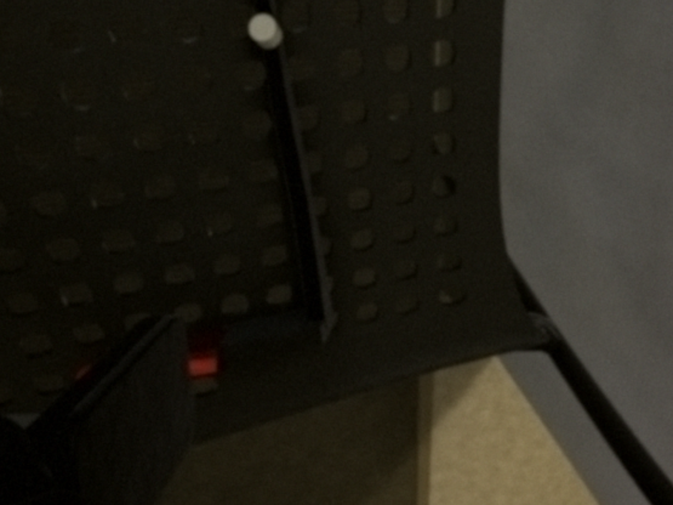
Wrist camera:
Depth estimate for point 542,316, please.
about 47.1cm

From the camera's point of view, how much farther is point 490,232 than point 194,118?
about 6.3cm

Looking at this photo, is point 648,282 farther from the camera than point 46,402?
yes

